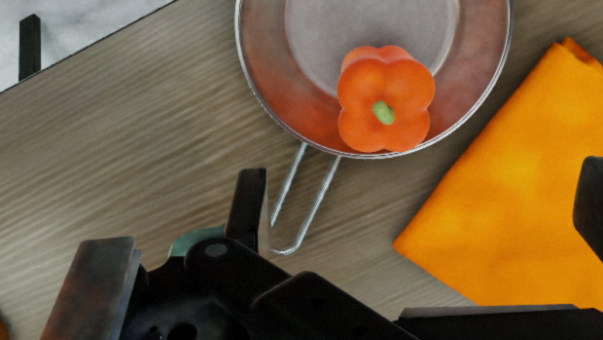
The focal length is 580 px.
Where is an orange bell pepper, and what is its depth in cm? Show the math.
Pixel: (367, 118)
Endpoints: (338, 98), (432, 98)
Size in the image = 432 - 338 = 94 px
True size ~ 4.3 cm
Distance = focal length * true size / size in the image = 580 * 4.3 / 94 = 26.5 cm
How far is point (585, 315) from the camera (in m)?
0.10
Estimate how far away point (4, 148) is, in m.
0.32
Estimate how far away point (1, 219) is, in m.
0.34
